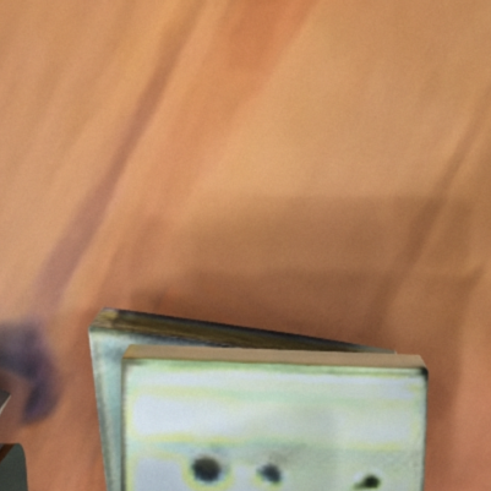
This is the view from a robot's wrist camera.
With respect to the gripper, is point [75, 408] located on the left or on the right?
left
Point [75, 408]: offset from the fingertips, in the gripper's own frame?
2.2 in to the left / 0.6 in down / 3.1 in forward
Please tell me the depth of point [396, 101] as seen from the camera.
approx. 8.5 in
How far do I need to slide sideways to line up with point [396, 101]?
0.9 in to the right
